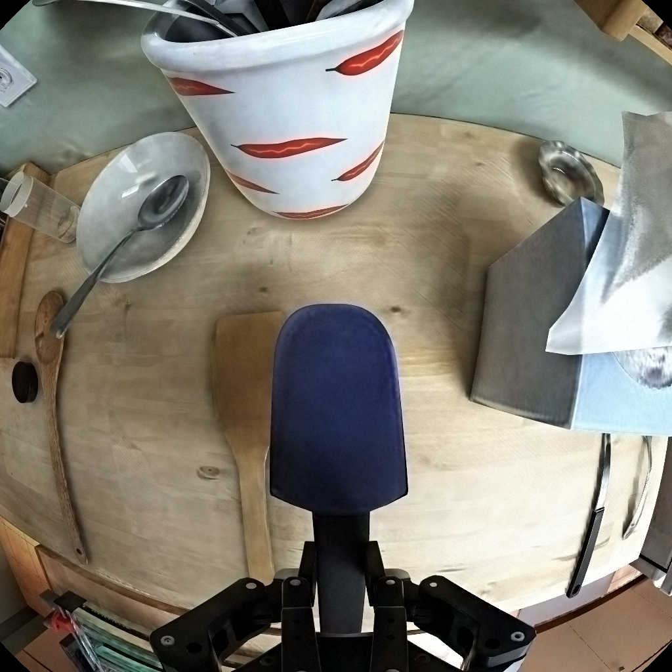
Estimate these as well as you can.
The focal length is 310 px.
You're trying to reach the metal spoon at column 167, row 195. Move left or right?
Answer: left
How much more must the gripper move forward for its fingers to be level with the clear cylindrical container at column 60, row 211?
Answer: 42 millimetres
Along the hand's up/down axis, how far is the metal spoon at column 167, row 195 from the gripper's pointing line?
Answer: 263 millimetres up
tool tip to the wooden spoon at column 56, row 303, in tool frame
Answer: 310 millimetres to the left, 171 millimetres up, 78 millimetres forward
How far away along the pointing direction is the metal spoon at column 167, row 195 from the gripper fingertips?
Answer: 62 millimetres
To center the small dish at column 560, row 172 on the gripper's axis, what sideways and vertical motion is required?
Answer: 244 millimetres to the right, 314 millimetres up
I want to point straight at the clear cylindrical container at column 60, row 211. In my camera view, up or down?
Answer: up
